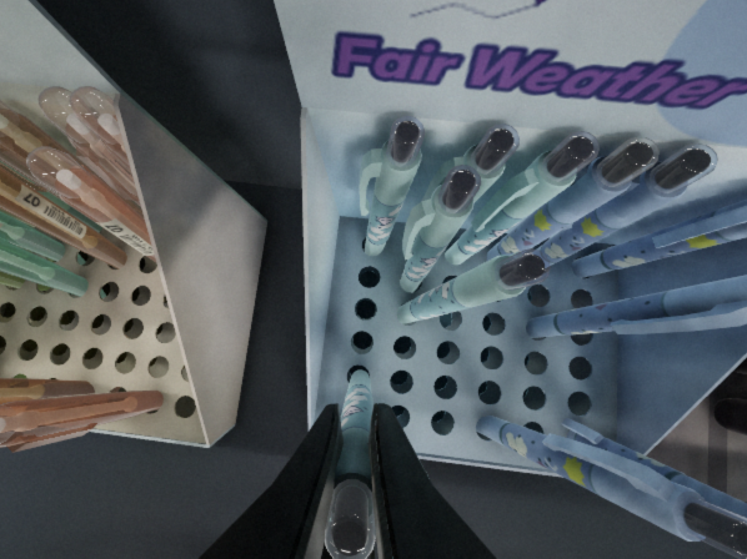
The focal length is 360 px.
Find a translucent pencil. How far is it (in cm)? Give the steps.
Pixel: (93, 190)
Opposite edges: (85, 215), (108, 187)
Span in pixels = √((108 − 85)² + (215 − 187)²) = 36 px
Physical span ≈ 1.1 cm
Depth = focal length × physical span ÷ span in pixels = 360 × 1.1 ÷ 36 = 11.0 cm
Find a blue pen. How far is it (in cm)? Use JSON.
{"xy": [615, 472], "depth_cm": 9.7}
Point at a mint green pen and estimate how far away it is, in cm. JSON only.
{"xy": [525, 196], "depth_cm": 10.4}
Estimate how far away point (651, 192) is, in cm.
9.5
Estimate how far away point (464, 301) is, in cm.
11.1
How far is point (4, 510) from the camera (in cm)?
20.9
